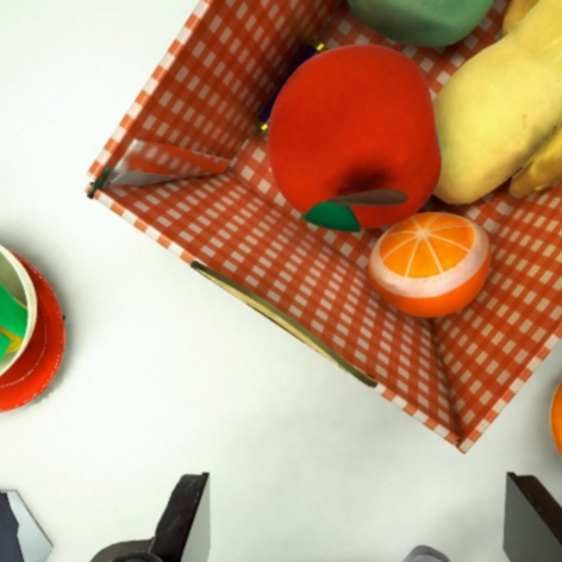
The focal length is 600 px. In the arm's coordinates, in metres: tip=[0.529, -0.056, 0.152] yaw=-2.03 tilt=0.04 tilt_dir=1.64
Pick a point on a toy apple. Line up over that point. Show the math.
Toy apple: at (379, 155)
Going straight down, the gripper lands at: (337, 332)
Gap right in the image ≈ 0.013 m
Gap up in the image ≈ 0.093 m
Image right, in the arm's axes = (cos(yaw), sin(yaw)) = (cos(-2.03), sin(-2.03)) = (-0.443, -0.896)
Image up, in the arm's axes = (-sin(yaw), cos(yaw)) = (0.896, -0.443)
Move = gap right × image right + gap up × image up = 0.013 × (-0.443, -0.896) + 0.093 × (0.896, -0.443) = (0.078, -0.053) m
New position = tip + move = (0.529, -0.056) + (0.078, -0.053) = (0.607, -0.109) m
Length of the move = √(0.078² + (-0.053)²) = 0.094 m
Lined up already (within 0.02 m)? 0.094 ≥ 0.02, so no
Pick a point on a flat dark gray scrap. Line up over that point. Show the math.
Flat dark gray scrap: at (4, 543)
Going straight down, the gripper lands at: (337, 332)
Gap right in the image ≈ -0.198 m
Gap up in the image ≈ -0.129 m
Image right, in the arm's axes = (cos(yaw), sin(yaw)) = (cos(-2.03), sin(-2.03)) = (-0.443, -0.896)
Image up, in the arm's axes = (-sin(yaw), cos(yaw)) = (0.896, -0.443)
Move = gap right × image right + gap up × image up = -0.198 × (-0.443, -0.896) + (-0.129) × (0.896, -0.443) = (-0.028, 0.235) m
New position = tip + move = (0.529, -0.056) + (-0.028, 0.235) = (0.501, 0.179) m
Length of the move = √((-0.028)² + 0.235²) = 0.237 m
Lined up already (within 0.02 m)? 0.237 ≥ 0.02, so no
